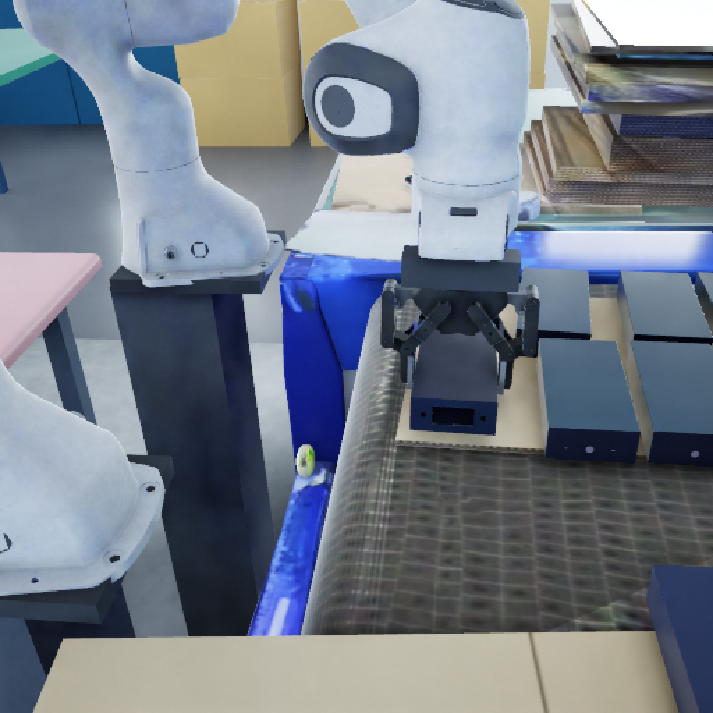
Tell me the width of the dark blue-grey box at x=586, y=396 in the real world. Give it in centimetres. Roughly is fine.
8 centimeters
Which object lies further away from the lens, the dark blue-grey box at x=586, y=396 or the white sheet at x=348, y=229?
the white sheet
